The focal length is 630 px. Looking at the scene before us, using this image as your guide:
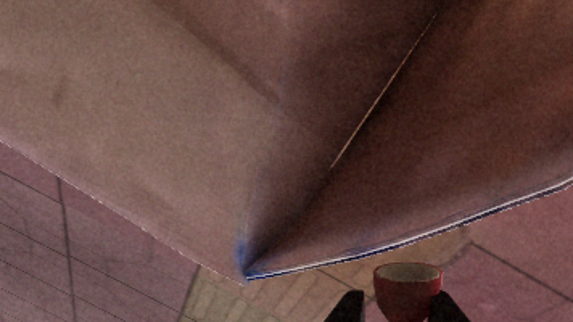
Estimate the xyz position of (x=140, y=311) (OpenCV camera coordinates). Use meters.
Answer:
(-0.378, 0.401, 1.775)

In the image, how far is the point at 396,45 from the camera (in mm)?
539

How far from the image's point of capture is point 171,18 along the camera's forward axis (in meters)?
0.453

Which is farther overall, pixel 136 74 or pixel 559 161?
pixel 136 74

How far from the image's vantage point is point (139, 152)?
1.428 ft

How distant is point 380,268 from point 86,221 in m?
1.397

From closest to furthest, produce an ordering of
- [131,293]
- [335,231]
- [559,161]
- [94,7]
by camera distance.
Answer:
[559,161]
[335,231]
[94,7]
[131,293]

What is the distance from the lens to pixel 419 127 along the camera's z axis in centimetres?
44.2

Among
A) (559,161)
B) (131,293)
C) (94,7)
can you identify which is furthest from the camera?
(131,293)

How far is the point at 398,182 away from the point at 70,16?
23.0 centimetres

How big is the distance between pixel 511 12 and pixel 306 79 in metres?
0.163

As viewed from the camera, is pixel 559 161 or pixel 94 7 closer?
pixel 559 161

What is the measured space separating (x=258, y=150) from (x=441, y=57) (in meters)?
0.159

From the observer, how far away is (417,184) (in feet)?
1.181

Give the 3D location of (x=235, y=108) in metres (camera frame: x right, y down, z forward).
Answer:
(-0.034, -0.037, 0.464)

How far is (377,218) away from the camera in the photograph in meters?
0.363

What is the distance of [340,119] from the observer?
0.504 metres

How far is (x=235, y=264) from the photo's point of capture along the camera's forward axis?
44.0 cm

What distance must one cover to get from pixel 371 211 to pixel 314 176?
4.50 inches

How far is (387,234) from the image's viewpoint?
12.88 inches

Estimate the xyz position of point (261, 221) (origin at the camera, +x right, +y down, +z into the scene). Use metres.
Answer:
(-0.016, 0.043, 0.460)

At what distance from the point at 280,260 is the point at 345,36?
21.0cm
